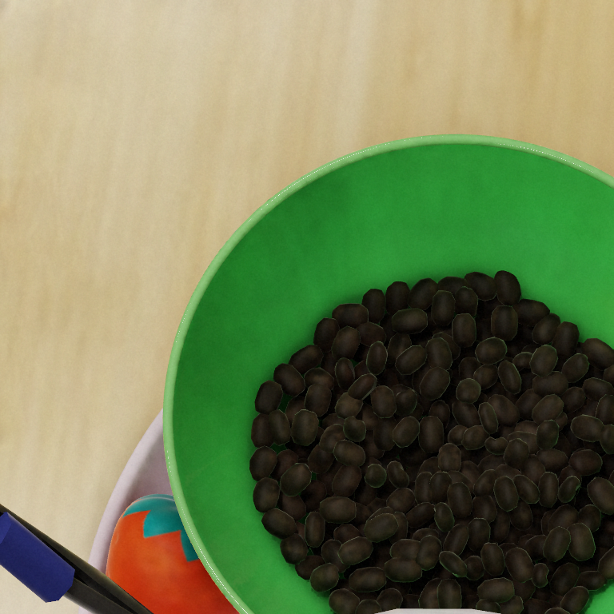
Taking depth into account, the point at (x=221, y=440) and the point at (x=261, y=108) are 12.3 centimetres apart.
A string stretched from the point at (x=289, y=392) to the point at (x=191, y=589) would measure 6.8 centimetres.
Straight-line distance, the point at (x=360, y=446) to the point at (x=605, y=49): 15.3 centimetres.
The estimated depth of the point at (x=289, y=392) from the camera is 68.1 centimetres.
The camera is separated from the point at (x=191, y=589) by 64.9 centimetres.
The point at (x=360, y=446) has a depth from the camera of 68.3 centimetres.
